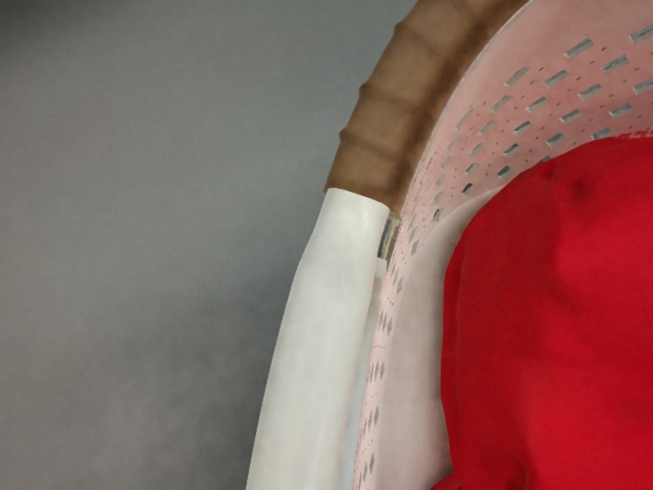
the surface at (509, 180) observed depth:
24.9 cm
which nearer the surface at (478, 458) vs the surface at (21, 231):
The surface at (478, 458)
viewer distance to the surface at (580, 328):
18.6 cm
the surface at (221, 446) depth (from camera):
27.3 cm
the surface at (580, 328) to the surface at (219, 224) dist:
13.1 cm
